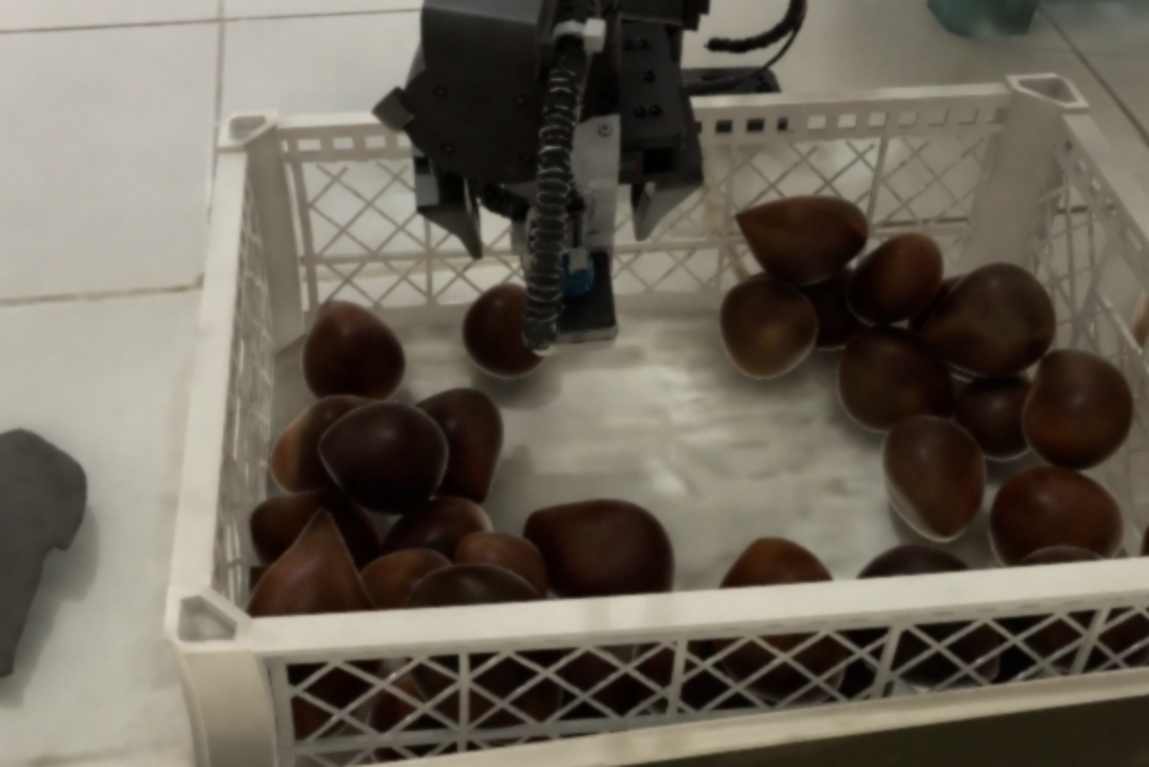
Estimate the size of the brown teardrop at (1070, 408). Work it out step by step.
Physical size ≈ 4.5 cm
Edge pixels: (1027, 396), (1131, 425)
Size in pixels = √((1131 - 1027)² + (425 - 396)²) = 108 px
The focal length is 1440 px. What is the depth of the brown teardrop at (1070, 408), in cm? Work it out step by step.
Depth = focal length · physical size / size in pixels = 1440 · 4.5 / 108 = 60.0 cm
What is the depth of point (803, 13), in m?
0.904
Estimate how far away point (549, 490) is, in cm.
68.2
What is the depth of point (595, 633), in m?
0.470
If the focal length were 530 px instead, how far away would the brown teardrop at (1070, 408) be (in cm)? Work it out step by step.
Depth = focal length · physical size / size in pixels = 530 · 4.5 / 108 = 22.1 cm
